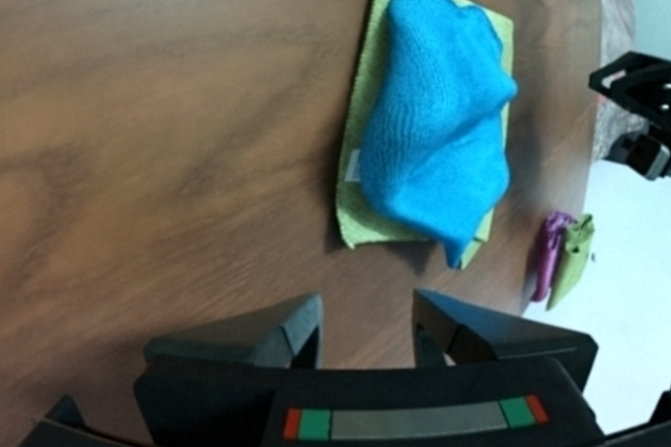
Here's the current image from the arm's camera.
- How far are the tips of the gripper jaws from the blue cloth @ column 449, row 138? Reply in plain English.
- The gap is 155 millimetres.
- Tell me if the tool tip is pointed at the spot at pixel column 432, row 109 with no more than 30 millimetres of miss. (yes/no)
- no
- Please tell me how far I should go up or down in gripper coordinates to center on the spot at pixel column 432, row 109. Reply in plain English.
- The up/down offset of the spot at pixel column 432, row 109 from the tool axis, in the gripper frame, is 71 millimetres up.
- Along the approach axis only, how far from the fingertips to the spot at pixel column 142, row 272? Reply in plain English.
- Roughly 18 millimetres ahead of the tips.
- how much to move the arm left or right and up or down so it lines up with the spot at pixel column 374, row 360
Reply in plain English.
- Move 10 millimetres right and 140 millimetres down to align with the spot at pixel column 374, row 360.
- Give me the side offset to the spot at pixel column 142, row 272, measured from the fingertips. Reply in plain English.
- Approximately 98 millimetres left.
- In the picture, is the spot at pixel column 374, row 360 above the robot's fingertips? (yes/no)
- No.
